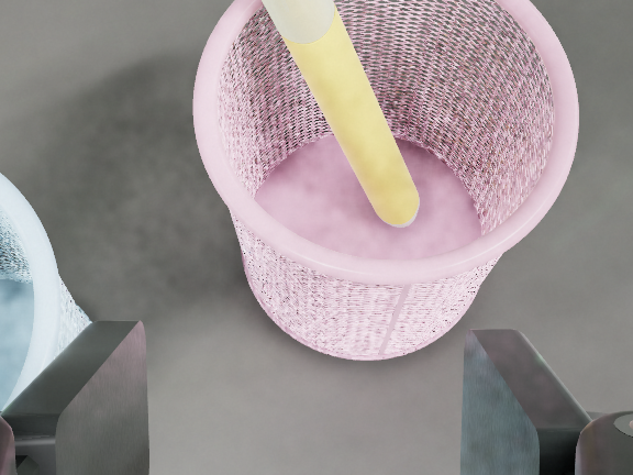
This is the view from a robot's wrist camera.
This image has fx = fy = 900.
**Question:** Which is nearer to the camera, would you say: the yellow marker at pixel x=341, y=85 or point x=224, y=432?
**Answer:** the yellow marker at pixel x=341, y=85

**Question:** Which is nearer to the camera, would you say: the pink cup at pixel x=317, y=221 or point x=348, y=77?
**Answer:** point x=348, y=77

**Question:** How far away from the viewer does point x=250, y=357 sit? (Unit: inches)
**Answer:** about 11.4in

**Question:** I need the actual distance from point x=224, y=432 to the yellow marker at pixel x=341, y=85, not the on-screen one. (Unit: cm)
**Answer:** about 11.7cm

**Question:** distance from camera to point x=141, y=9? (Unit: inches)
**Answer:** about 13.1in

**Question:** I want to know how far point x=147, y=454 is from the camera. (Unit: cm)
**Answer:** about 11.2cm

